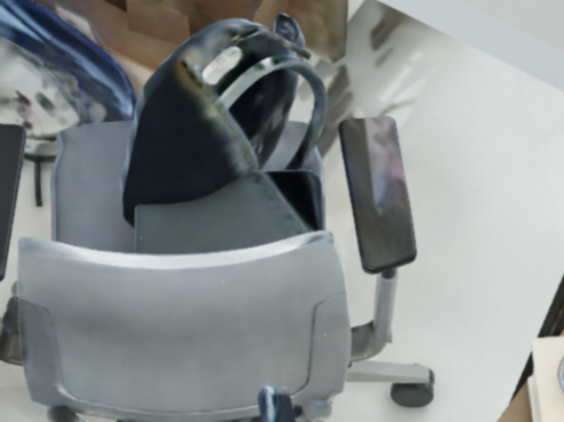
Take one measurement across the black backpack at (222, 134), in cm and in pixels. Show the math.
True span ≈ 28.2 cm
Edges: (127, 144), (324, 124)
Span in the image = √((324 − 127)² + (144 − 124)²) = 198 px
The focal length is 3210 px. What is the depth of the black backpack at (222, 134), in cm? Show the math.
Distance from the camera = focal length × true span ÷ span in the image = 3210 × 28.2 ÷ 198 = 457.2 cm
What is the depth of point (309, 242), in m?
4.152
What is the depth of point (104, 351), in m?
4.470
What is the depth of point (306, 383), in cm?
457.7
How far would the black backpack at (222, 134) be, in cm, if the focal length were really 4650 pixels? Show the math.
Distance from the camera = focal length × true span ÷ span in the image = 4650 × 28.2 ÷ 198 = 662.3 cm
